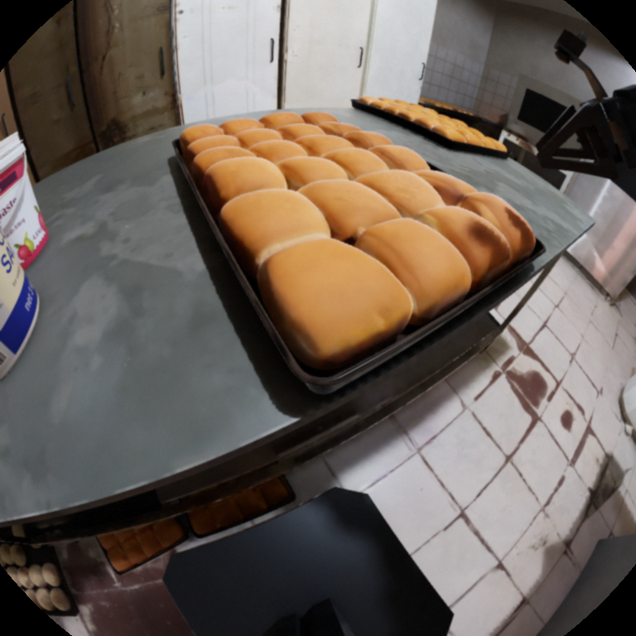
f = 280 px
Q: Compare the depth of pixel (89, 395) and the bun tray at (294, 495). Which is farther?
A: the bun tray at (294, 495)
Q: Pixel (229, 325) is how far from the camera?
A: 21.0 centimeters
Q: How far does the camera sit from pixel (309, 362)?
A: 17.5 centimeters
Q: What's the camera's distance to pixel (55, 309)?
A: 20.3 centimeters
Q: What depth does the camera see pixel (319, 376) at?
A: 18.5 centimeters
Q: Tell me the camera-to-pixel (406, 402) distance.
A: 81.6 centimeters
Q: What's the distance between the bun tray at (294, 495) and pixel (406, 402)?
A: 47.0 centimeters
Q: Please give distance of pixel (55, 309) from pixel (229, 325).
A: 21.5 centimeters
